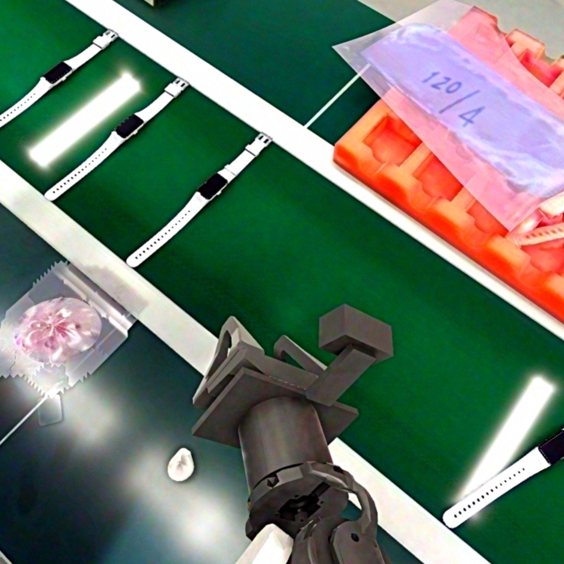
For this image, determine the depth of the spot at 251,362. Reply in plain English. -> The distance between the camera and the spot at 251,362 comes out to 36.3cm.
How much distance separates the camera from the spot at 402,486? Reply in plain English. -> Seen from the camera, the spot at 402,486 lies at a depth of 59.3cm.
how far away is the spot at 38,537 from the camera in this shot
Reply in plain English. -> The spot at 38,537 lies at roughly 55.8cm from the camera.
